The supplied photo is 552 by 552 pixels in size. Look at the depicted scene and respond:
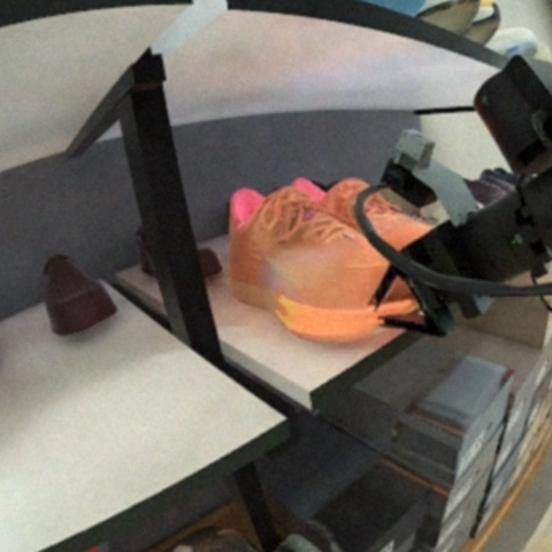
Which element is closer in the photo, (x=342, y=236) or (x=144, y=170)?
(x=144, y=170)

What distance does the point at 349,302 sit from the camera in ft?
1.024

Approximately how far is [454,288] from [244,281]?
1.149 feet

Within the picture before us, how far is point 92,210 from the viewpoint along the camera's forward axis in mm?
703

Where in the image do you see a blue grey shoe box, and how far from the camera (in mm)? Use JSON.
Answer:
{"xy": [420, 444], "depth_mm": 546}

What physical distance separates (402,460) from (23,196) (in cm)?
85.8

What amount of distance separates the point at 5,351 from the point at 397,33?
632mm

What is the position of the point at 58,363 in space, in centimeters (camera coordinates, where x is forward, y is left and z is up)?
(39.2, 25.9, -9.8)

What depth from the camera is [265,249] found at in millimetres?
401

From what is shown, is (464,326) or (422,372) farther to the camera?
(464,326)

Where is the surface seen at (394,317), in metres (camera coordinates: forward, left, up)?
(0.288, -0.093, -0.031)

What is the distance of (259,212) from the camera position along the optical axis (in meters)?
0.405

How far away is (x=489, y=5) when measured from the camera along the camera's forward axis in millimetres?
366

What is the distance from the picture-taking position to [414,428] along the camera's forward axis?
21.61 inches

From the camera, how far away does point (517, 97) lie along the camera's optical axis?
19.9cm

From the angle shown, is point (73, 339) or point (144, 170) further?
point (73, 339)

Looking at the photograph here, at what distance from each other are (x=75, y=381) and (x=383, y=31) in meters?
0.446

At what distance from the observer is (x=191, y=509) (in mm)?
961
